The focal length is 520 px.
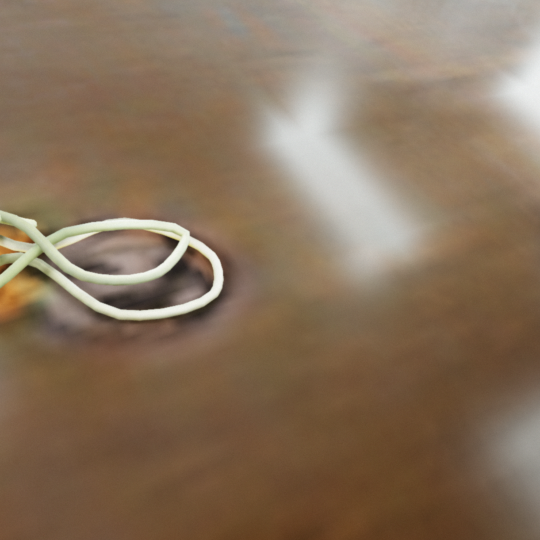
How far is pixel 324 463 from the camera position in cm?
23.1

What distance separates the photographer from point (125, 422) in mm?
228

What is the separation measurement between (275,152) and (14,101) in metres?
0.177

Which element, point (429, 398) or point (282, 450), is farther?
point (429, 398)

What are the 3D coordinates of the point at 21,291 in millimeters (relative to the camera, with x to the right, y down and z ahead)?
(-122, 11, 260)

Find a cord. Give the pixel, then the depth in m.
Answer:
[56,239], 0.248 m

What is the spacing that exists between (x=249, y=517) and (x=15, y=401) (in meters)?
0.110

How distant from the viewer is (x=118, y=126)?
35.1 centimetres

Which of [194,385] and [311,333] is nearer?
[194,385]

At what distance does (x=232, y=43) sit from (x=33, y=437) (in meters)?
0.355

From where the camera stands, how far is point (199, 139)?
0.358 m

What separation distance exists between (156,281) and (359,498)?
14.4 centimetres

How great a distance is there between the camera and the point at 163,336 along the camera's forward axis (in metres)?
0.257

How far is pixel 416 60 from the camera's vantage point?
487mm

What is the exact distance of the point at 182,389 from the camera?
0.242 meters

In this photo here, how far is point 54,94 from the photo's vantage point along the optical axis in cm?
36.1

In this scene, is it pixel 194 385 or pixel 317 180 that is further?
pixel 317 180

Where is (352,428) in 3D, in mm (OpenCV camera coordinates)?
(38, 73, 244)
